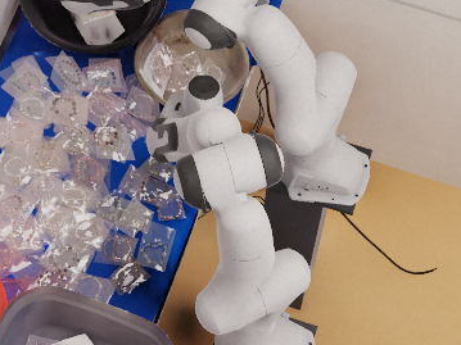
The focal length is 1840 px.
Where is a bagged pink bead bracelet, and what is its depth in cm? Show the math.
Location: (78, 169)
Edge pixels: (69, 160), (105, 174)
Apparent span = sqrt((105 - 69)^2 + (174 - 160)^2) = 39 px
True span ≈ 8.9 cm
Depth = focal length * true span / apparent span = 1840 * 8.9 / 39 = 419.9 cm
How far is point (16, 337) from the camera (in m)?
4.063
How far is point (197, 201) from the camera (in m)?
3.599
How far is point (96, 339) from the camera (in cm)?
412.1
